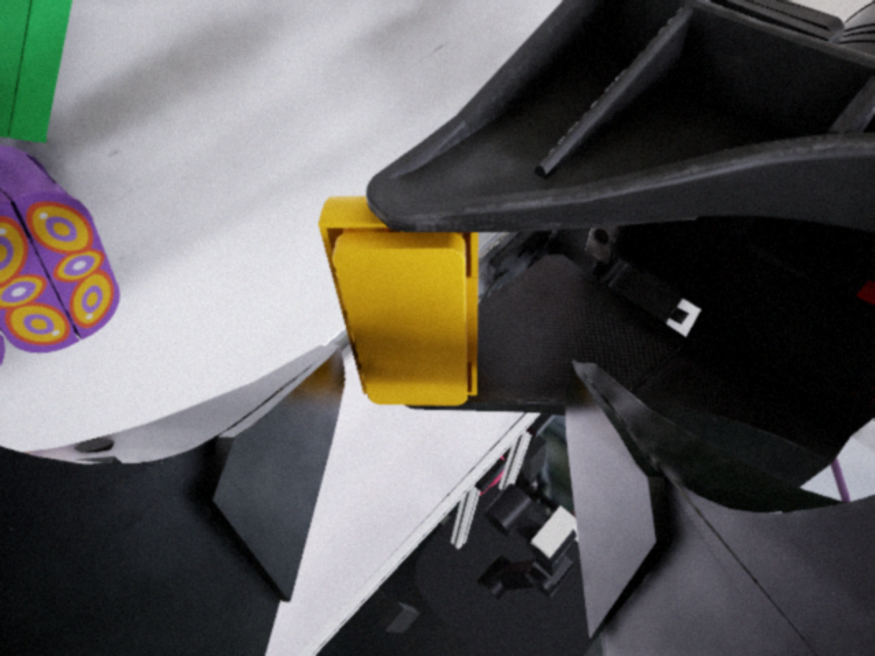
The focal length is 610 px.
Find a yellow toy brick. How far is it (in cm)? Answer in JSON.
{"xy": [419, 361], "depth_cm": 14.8}
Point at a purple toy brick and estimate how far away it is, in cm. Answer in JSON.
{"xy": [90, 306], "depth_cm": 21.9}
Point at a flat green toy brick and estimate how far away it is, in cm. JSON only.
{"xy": [26, 103], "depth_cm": 16.6}
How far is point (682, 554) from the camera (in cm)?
7.4
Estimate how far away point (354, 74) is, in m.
0.294
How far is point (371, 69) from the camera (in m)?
0.300
